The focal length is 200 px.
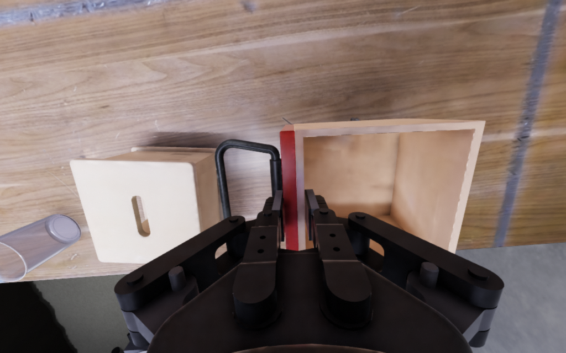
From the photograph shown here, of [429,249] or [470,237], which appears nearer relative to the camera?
[429,249]

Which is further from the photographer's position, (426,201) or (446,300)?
(426,201)

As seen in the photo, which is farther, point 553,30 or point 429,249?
point 553,30

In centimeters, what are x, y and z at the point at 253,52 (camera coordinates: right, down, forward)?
(-4.4, -18.6, 30.1)

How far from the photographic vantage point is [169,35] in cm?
29.7

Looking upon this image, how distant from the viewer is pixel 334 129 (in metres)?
0.12

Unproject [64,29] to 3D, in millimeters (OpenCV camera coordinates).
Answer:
(-322, -217, 297)

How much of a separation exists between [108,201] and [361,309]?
1.038ft

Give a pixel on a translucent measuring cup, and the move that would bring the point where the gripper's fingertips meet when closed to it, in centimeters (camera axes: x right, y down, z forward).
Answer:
[26, 241], offset (-41.3, 8.0, 16.5)

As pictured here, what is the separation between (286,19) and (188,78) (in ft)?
0.56

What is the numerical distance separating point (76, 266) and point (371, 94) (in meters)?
0.67

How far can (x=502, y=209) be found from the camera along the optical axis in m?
0.37

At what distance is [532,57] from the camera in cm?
29.7

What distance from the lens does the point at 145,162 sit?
0.788ft

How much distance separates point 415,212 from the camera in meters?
0.18

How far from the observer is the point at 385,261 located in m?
0.09

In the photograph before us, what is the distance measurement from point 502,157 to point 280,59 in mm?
404

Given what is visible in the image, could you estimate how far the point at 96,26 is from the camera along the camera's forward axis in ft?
0.97
